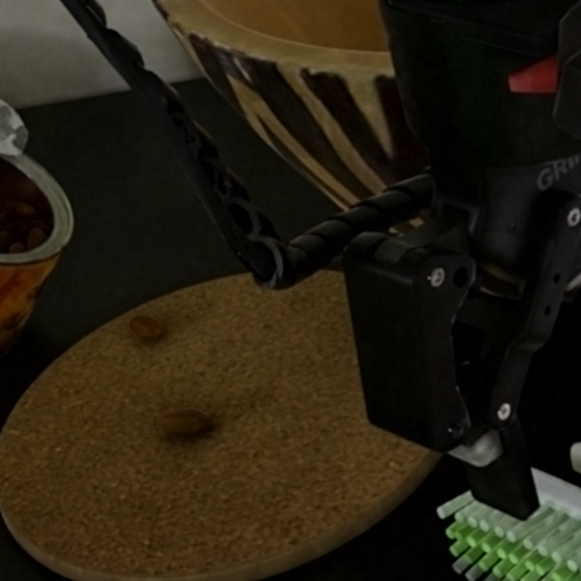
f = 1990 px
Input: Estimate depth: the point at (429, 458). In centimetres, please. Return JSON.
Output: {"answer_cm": 70.8}
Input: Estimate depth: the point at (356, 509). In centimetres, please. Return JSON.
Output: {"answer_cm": 69.3}
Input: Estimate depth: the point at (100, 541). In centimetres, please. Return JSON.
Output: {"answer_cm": 71.3}
